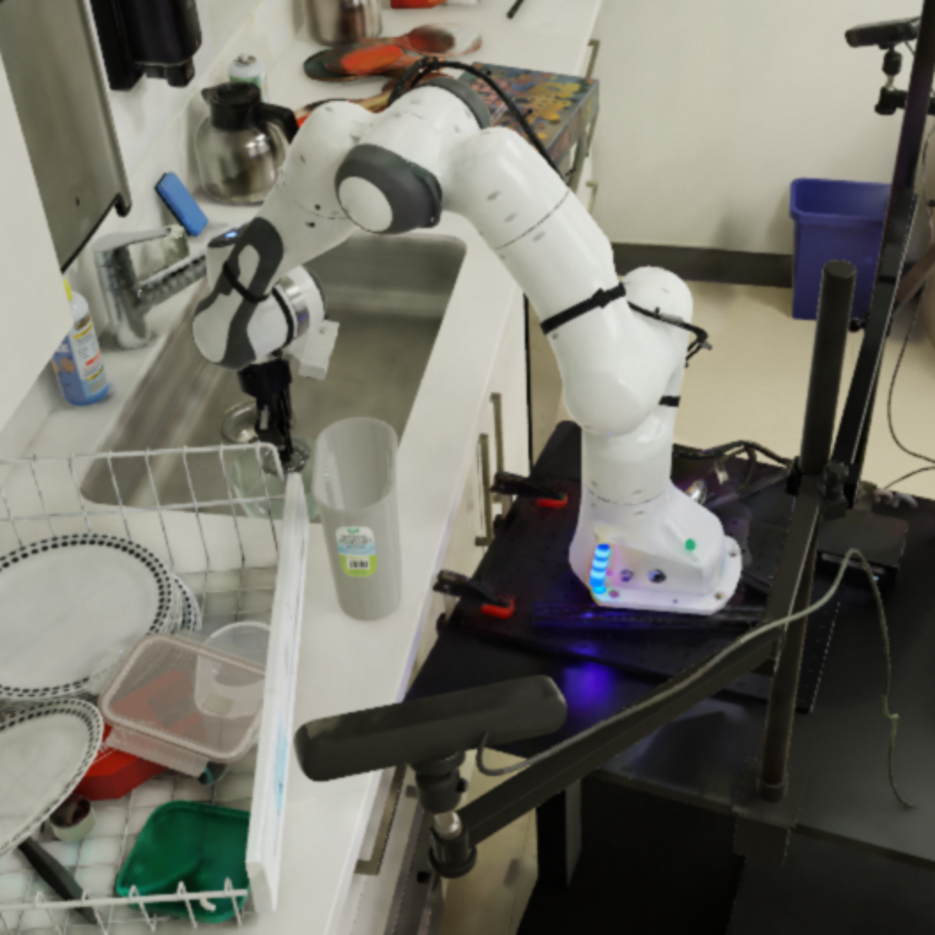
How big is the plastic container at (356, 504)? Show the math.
Actual span ≈ 25.1 cm
Opposite edges: (352, 417), (359, 620)
Apparent span = √((359 − 352)² + (620 − 417)²) = 203 px
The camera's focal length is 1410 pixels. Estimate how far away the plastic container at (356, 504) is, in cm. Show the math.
Distance from the camera = focal length × actual span ÷ apparent span = 1410 × 25.1 ÷ 203 = 174.3 cm
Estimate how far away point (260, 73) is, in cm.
256.1
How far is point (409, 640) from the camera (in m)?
1.737
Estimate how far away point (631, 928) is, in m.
2.254
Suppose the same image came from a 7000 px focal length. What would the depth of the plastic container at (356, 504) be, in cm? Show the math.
Distance from the camera = focal length × actual span ÷ apparent span = 7000 × 25.1 ÷ 203 = 865.5 cm
